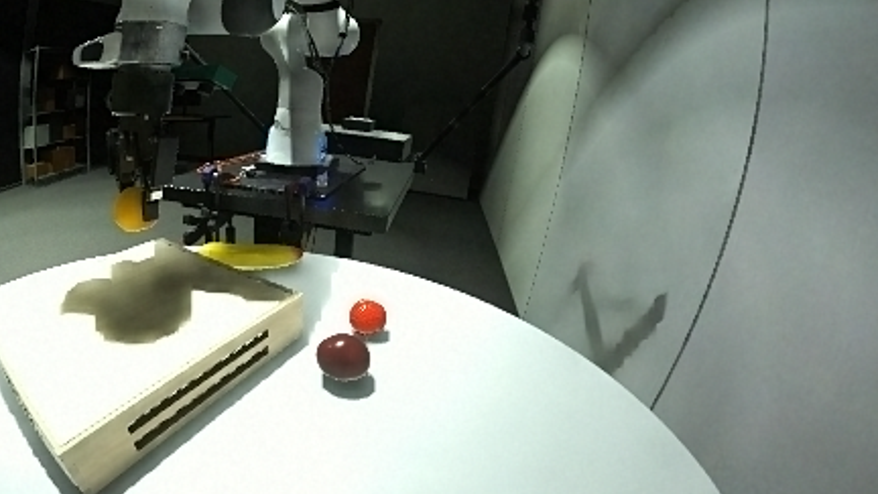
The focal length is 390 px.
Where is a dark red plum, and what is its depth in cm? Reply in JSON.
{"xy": [350, 350], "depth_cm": 35.6}
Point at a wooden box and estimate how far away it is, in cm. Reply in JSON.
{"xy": [92, 350], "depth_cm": 25.7}
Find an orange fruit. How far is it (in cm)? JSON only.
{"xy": [127, 204], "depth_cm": 35.9}
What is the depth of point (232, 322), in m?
0.348
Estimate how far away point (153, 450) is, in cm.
24.5
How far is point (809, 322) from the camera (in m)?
0.375
